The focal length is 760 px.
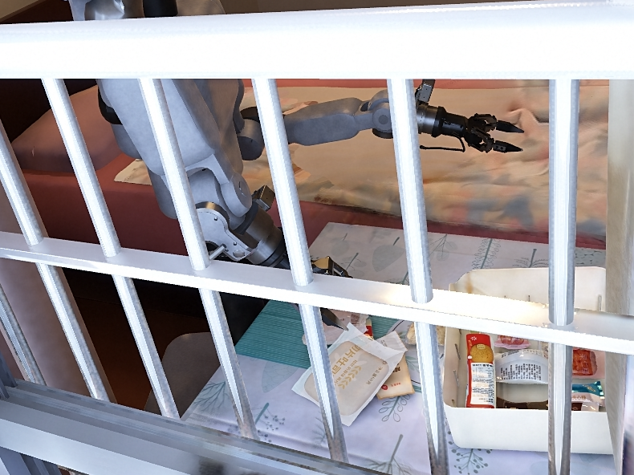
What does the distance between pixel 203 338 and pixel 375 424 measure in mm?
991

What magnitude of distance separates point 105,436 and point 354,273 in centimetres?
72.7

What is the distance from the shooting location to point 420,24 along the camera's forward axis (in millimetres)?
508

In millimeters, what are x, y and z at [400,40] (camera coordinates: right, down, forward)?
(57, -133, 513)

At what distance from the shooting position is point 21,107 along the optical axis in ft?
8.681

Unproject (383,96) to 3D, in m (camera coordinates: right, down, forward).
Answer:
(0.145, -0.309, 1.673)

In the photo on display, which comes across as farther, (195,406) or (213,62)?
(195,406)

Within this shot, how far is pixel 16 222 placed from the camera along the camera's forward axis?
1.193m

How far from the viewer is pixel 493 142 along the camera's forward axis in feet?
5.362

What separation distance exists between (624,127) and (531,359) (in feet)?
1.861

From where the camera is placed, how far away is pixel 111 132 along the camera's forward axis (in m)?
2.429

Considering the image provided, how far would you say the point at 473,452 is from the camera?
1.084m

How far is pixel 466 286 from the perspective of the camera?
51.48 inches

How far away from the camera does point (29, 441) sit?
905mm

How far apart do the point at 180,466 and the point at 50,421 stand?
7.58 inches

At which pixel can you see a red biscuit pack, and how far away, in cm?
(484, 369), 112.6 cm

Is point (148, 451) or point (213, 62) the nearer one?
point (213, 62)

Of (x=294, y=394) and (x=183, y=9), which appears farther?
(x=183, y=9)
